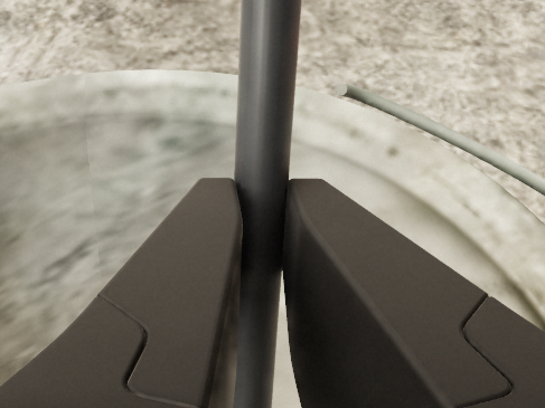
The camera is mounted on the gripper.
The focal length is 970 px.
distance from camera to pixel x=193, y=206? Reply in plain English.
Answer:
The depth of pixel x=193, y=206 is 9.8 cm.
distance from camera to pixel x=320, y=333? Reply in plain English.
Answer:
The depth of pixel x=320, y=333 is 9.2 cm.
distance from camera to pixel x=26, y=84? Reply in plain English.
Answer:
The depth of pixel x=26, y=84 is 28.9 cm.
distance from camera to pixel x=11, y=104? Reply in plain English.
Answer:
The depth of pixel x=11, y=104 is 28.4 cm.
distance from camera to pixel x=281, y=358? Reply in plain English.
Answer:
The depth of pixel x=281, y=358 is 37.0 cm.
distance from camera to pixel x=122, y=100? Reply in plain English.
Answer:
The depth of pixel x=122, y=100 is 28.8 cm.
